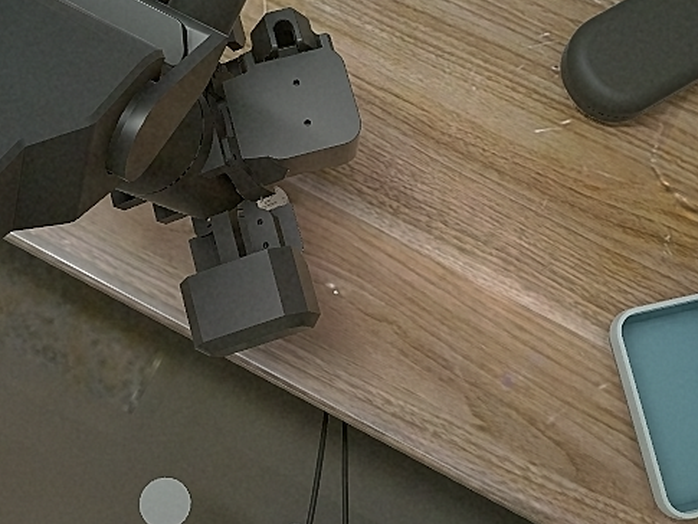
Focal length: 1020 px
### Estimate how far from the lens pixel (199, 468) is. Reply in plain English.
Maybe 142.5 cm.

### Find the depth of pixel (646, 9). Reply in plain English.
61.9 cm, roughly.

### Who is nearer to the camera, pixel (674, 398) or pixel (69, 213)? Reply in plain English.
Pretty sure it's pixel (69, 213).

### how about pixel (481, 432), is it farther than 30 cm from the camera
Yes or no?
Yes.

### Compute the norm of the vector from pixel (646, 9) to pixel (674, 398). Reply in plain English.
Estimated: 23.2 cm.

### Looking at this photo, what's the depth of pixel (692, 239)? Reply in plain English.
It's 62.6 cm away.

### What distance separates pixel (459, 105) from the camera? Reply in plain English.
Roughly 63.5 cm from the viewpoint.

